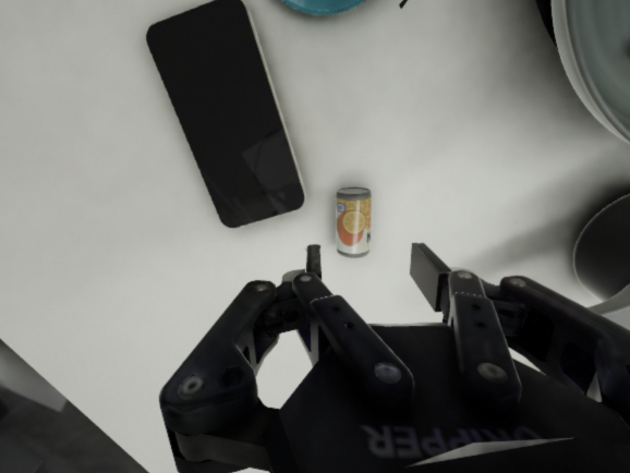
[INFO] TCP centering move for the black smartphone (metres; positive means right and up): (-0.104, +0.088)
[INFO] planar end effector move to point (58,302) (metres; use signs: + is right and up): (-0.274, -0.082)
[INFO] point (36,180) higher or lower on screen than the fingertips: higher
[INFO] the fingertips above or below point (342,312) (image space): above
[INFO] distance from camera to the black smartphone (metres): 0.194
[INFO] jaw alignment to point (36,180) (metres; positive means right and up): (-0.260, +0.035)
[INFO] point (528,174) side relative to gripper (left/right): right
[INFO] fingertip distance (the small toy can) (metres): 0.043
